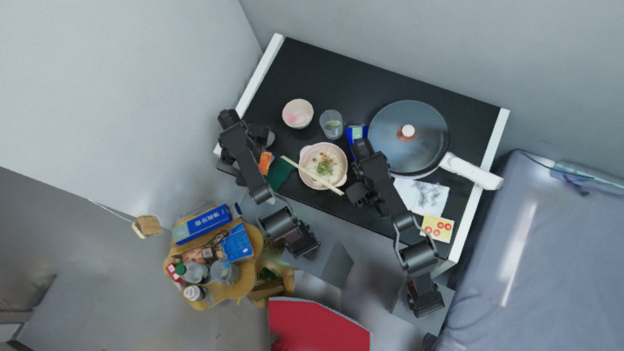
Not the pixel distance, the real one: how far is the pink bowl located at (x=307, y=149) from the flat blue packet located at (x=238, y=238)?
[A] 42 centimetres
[B] 87 centimetres
[A]
Answer this for the image: the small pale bowl located at (x=292, y=111) closer to the camera than the glass pot lid located at (x=408, y=142)?
[A] No
[B] Yes
[A]
What distance is pixel (x=418, y=172) from the camera at?
[A] 228 centimetres
[B] 747 centimetres
[C] 126 centimetres
[D] 413 centimetres
[C]
What's the distance to the long blue carton located at (x=227, y=215) from the camera position?
[A] 155 centimetres
[B] 319 centimetres
[A]
